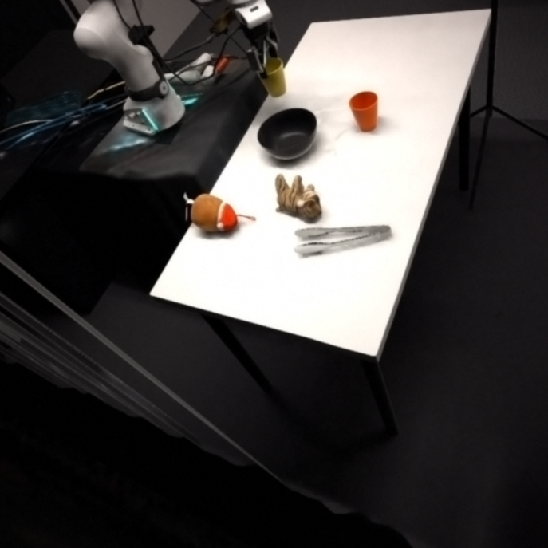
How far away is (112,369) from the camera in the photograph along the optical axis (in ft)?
6.898

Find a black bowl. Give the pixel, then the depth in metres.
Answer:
[296, 132], 1.440 metres

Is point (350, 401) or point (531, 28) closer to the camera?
point (350, 401)

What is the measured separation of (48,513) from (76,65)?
91.56 inches

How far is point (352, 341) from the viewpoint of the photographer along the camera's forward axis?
102.5 cm

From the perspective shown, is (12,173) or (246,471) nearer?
(246,471)

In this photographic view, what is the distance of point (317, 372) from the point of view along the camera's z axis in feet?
5.969

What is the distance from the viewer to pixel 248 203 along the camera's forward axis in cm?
134.5

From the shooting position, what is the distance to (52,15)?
2.615 meters

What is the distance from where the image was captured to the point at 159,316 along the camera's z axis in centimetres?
219.0

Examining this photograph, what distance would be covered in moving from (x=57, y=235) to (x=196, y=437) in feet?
3.360

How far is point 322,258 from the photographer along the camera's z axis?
3.827 ft

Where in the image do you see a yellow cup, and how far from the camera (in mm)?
(275, 74), 1366 mm

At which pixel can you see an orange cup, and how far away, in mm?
[368, 120], 1319 mm

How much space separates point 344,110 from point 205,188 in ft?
1.551

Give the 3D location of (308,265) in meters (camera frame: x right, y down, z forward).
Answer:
(0.081, -0.021, 1.167)

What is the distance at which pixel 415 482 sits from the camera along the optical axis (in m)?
1.526

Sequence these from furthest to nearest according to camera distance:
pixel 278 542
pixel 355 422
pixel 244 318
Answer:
1. pixel 355 422
2. pixel 278 542
3. pixel 244 318

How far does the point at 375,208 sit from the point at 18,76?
80.35 inches

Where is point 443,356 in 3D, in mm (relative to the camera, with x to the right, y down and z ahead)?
(583, 283, 1717)
